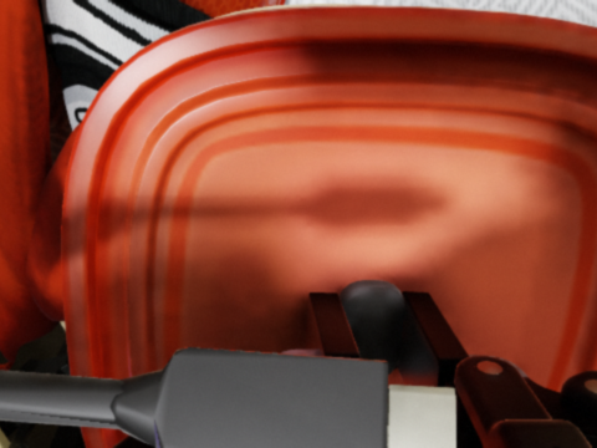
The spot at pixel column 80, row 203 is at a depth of 5.7 inches.
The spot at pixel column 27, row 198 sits 17.2 inches from the camera.
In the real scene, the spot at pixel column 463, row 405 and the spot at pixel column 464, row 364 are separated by 0.3 inches, point to point.
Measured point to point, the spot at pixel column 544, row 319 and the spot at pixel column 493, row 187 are 1.6 inches apart.
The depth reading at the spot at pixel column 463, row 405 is 4.8 inches.
